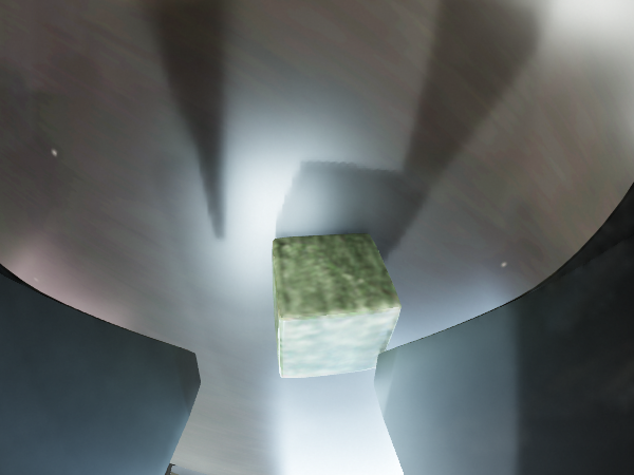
[INFO] alignment offset from the tool axis to the point at (333, 131): 1.2 cm to the right / 6.2 cm up.
[INFO] the point at (603, 143) lateral position vs fingertips: 10.3 cm to the right.
[INFO] remaining stroke from the jaw tips to the point at (29, 280): 4.1 cm.
[INFO] the point at (29, 280) side relative to gripper (left/right): Left.
[INFO] Wrist image vertical direction from the tool axis for the point at (603, 143): Up.
